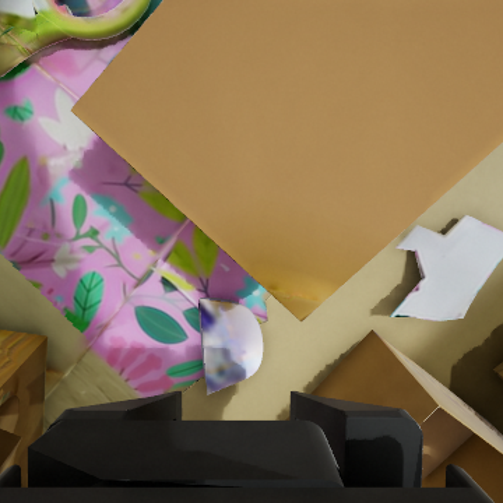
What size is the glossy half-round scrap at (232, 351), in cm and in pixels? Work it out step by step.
Physical size ≈ 5.4 cm
Edge pixels: (228, 299), (235, 384)
Apparent size = √((235 − 228)² + (384 − 299)²) = 85 px
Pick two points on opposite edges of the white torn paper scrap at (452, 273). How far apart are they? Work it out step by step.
Physical size ≈ 5.4 cm
Edge pixels: (449, 319), (457, 222)
Apparent size = √((457 − 449)² + (319 − 222)²) = 97 px
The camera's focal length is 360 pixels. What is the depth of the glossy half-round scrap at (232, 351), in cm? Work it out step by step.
Distance from the camera = focal length × physical size / apparent size = 360 × 5.4 / 85 = 22.9 cm
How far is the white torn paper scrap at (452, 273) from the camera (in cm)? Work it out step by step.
Distance from the camera = focal length × physical size / apparent size = 360 × 5.4 / 97 = 20.0 cm
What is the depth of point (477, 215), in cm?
20.3
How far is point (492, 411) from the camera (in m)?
0.238
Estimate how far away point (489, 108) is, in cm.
12.1
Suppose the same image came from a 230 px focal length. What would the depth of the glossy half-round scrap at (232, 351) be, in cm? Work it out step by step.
Distance from the camera = focal length × physical size / apparent size = 230 × 5.4 / 85 = 14.6 cm
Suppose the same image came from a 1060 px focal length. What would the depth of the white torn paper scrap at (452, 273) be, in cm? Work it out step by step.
Distance from the camera = focal length × physical size / apparent size = 1060 × 5.4 / 97 = 59.0 cm
